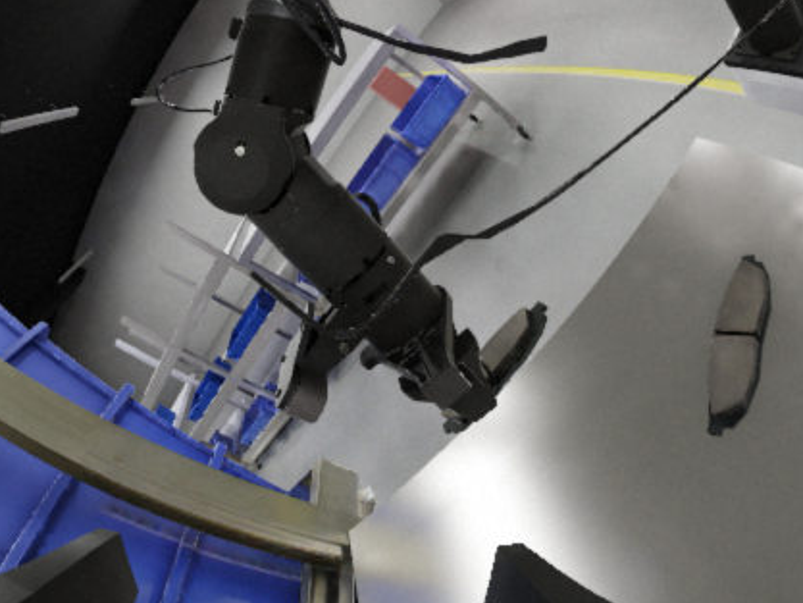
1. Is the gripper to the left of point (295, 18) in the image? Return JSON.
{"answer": false}
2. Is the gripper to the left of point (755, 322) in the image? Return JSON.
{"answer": true}
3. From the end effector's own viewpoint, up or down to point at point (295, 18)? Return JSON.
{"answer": "up"}
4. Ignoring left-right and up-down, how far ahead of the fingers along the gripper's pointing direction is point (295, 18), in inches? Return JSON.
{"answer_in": 5.1}
